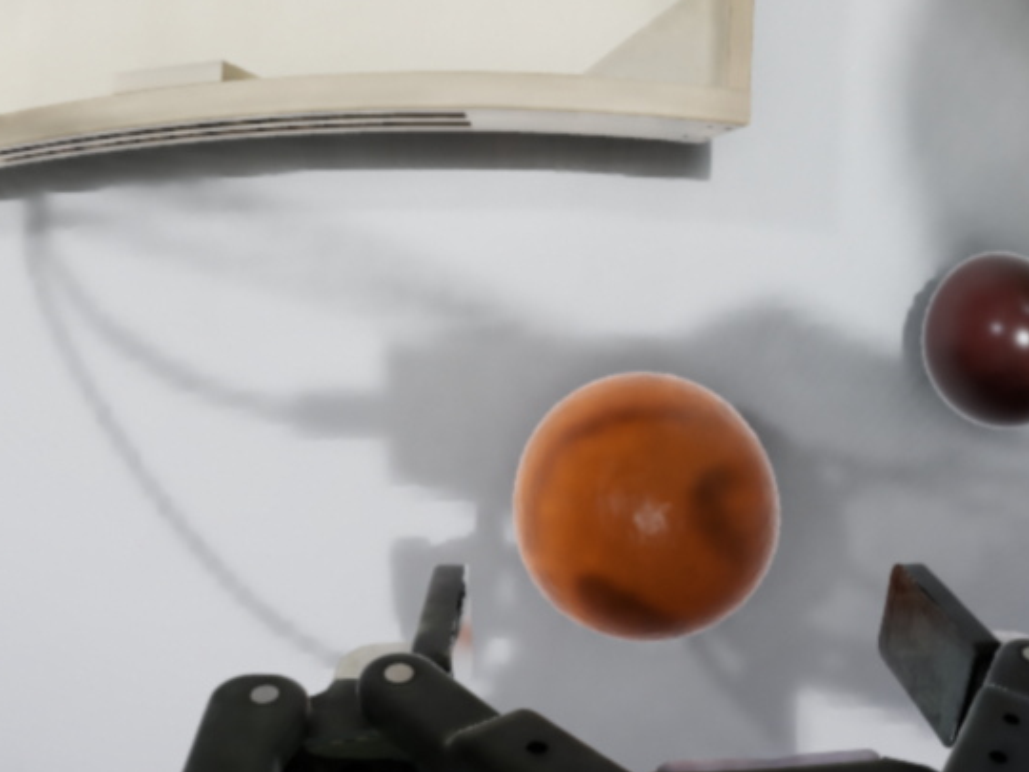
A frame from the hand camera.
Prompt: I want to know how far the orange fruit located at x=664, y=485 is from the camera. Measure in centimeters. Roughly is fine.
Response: About 19 cm

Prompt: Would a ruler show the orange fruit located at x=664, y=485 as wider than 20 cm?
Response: No

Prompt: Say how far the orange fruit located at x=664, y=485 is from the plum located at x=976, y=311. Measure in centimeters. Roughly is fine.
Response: About 11 cm

